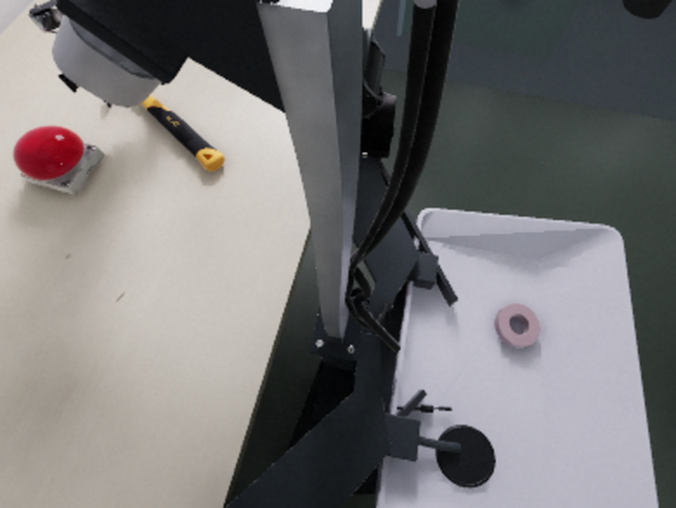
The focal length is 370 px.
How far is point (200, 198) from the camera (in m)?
0.588
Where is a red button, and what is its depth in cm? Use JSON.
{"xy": [35, 149], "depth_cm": 52.9}
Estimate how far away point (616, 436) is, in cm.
44.4
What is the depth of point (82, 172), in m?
0.579
